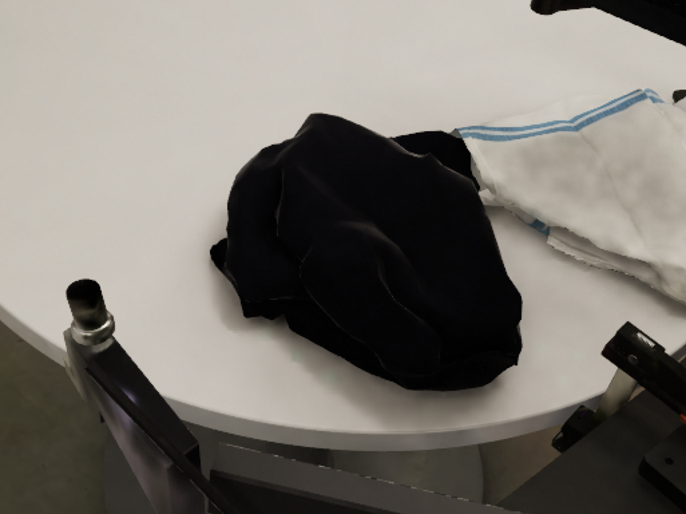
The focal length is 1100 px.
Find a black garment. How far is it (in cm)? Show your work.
Position in the image: (421, 307)
Edge pixels: (234, 179), (522, 301)
Size in pixels = sqrt((522 - 234)^2 + (301 - 179)^2) = 313 px
Actual size ≈ 27.1 cm
Depth = focal length * actual size / size in pixels = 1100 * 27.1 / 313 = 95.2 cm
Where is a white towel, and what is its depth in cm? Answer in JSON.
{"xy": [552, 174], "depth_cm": 107.2}
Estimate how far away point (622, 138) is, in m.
1.089
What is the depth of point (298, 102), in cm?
115.9
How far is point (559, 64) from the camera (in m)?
1.246
